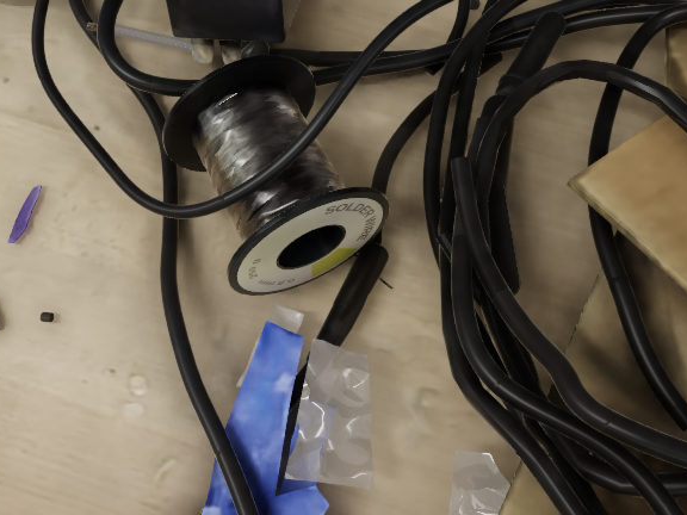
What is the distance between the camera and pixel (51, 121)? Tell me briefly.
About 0.277 m.

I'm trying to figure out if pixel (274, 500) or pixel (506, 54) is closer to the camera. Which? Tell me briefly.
pixel (274, 500)

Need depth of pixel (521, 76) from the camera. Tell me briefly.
Maybe 0.264 m.

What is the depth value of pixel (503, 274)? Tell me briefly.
Approximately 0.234 m.

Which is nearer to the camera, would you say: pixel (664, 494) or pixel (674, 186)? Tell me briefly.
Pixel (664, 494), I think.

